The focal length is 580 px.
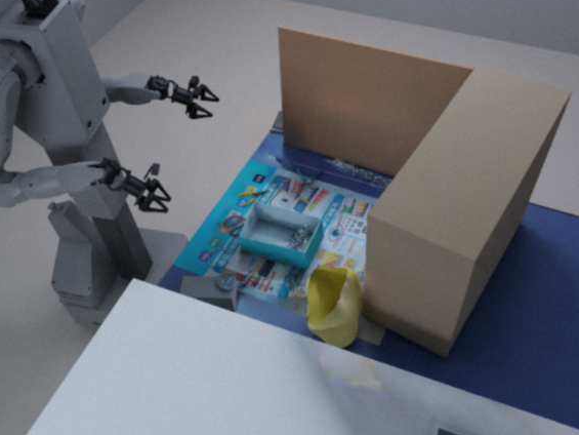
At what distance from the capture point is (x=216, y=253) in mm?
2178

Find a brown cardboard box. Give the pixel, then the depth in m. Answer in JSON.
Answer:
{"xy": [505, 142], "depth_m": 1.675}

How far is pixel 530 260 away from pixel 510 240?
10.1 centimetres

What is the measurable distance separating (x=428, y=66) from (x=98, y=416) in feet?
4.919

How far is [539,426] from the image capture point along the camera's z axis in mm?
1500

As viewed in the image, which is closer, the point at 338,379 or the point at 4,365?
the point at 338,379

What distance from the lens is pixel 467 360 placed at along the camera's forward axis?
1.840 m

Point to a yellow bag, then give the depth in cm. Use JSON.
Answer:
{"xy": [329, 290], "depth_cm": 196.5}

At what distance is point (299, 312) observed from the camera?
1.992 m

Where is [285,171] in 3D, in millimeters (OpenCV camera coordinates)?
(-18, -191, 2432)

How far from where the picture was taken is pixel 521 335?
1883mm

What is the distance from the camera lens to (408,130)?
2185 millimetres

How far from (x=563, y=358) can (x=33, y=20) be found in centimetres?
190.1

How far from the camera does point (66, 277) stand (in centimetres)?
260.7

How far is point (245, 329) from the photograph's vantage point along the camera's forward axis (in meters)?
1.736

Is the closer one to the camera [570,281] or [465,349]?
[465,349]

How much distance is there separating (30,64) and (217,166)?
1.850 m

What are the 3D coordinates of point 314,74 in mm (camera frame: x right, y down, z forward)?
(93, -543, 2212)

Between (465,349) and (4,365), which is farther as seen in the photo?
(4,365)
